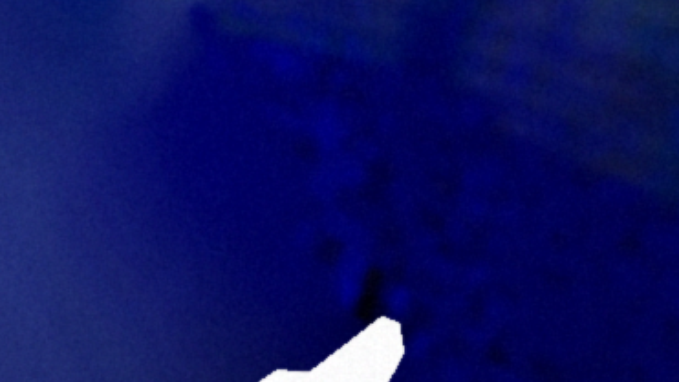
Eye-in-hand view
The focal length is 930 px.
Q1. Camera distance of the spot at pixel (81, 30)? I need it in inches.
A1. Depth: 7.9 inches.

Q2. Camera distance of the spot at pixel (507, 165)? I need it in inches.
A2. Depth: 6.8 inches.

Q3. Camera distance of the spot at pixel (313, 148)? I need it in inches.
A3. Depth: 7.3 inches.

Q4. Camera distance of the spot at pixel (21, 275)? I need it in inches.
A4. Depth: 8.3 inches.

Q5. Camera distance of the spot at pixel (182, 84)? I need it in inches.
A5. Depth: 7.6 inches.

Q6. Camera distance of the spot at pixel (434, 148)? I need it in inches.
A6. Depth: 7.0 inches.

